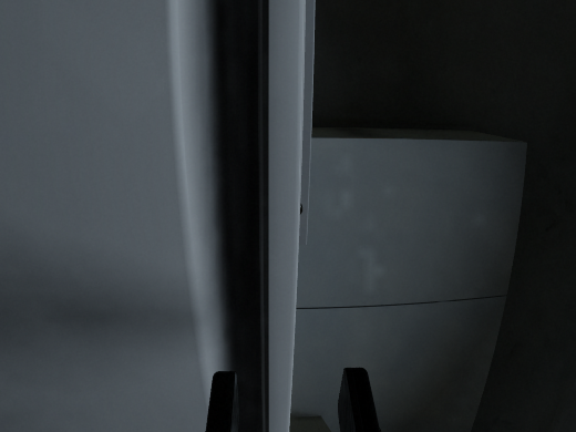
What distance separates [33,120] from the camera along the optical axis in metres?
0.11

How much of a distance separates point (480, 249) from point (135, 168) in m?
0.93

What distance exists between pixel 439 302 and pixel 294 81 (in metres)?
0.93

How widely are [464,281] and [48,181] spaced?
0.96 m

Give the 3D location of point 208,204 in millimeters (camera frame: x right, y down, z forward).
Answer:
(-26, -4, 143)

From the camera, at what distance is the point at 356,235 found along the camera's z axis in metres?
0.89

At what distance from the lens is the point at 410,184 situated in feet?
2.85

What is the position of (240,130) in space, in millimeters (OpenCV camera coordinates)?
(-15, -27, 136)

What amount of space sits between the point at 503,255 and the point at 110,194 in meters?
0.98

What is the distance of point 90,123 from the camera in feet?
0.38

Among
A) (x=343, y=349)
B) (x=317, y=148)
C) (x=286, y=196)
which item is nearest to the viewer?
(x=286, y=196)

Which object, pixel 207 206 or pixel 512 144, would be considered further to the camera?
pixel 512 144

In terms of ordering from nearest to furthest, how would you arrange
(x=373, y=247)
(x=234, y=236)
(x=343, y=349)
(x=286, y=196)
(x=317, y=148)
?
(x=286, y=196)
(x=234, y=236)
(x=317, y=148)
(x=373, y=247)
(x=343, y=349)

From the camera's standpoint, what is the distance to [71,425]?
0.19 m

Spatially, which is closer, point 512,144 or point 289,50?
point 289,50

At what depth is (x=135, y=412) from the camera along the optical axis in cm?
18.2

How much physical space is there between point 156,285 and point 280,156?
6.4 centimetres

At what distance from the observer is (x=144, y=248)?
0.14 meters

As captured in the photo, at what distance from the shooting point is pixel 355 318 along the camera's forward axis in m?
0.95

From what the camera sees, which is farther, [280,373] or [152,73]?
[280,373]

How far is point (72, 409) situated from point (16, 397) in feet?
0.11

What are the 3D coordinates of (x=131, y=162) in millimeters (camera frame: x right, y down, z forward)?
(-47, -16, 123)

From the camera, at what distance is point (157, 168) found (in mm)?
124
